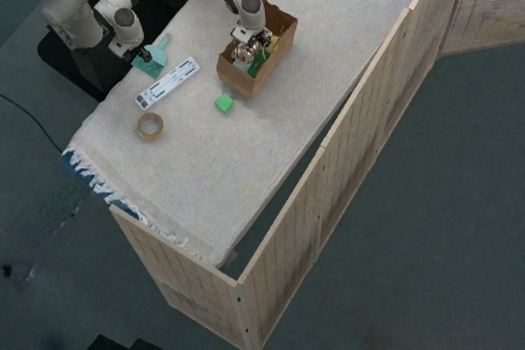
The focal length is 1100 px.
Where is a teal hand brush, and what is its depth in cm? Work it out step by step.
Position in the image: (161, 61)
Endpoints: (143, 71), (169, 32)
Size in the image = √((169 - 143)² + (71 - 32)²) = 47 px
True size ≈ 19.1 cm
Depth = focal length · true size / size in the image = 1100 · 19.1 / 47 = 447.0 cm
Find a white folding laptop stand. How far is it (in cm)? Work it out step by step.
Position in the image: (179, 75)
Endpoints: (138, 105), (195, 62)
Size in the image = √((195 - 138)² + (105 - 62)²) = 71 px
True size ≈ 28.0 cm
Depth = focal length · true size / size in the image = 1100 · 28.0 / 71 = 433.8 cm
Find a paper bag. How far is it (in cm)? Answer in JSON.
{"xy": [243, 84], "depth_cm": 413.7}
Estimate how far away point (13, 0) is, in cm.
531.0
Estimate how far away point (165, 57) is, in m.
4.360
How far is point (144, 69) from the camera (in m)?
4.347
